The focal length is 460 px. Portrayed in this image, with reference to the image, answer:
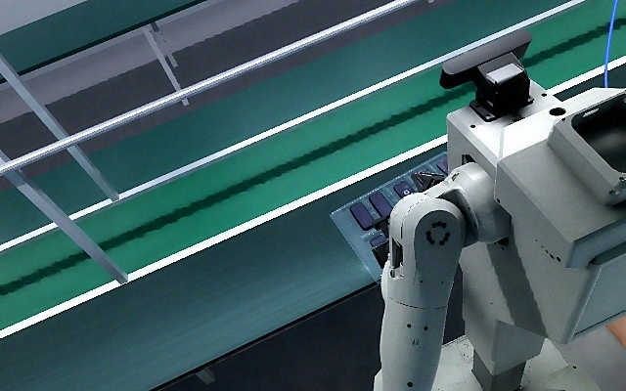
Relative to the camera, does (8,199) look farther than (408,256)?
Yes

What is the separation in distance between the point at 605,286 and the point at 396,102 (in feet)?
4.601

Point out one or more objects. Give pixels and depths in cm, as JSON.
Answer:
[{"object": "clear plastic phone tray", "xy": [357, 240], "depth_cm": 155.5}]

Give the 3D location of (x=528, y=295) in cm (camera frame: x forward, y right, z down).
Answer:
(87.5, 40.6, 18.9)

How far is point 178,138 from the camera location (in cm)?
219.9

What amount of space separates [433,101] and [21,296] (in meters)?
1.809

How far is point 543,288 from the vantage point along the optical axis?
80.5 centimetres

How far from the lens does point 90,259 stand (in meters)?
1.819

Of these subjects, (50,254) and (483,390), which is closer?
(483,390)

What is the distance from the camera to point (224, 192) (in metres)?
1.888

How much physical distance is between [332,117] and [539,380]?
49.65 inches

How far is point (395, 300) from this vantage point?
0.862 m

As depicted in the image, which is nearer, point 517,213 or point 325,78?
point 517,213

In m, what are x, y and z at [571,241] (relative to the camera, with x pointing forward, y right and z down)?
(0.592, 0.330, 0.059)

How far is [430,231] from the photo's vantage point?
0.817m

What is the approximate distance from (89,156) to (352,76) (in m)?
1.335

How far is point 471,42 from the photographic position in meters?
2.146

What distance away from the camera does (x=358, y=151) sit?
1860 mm
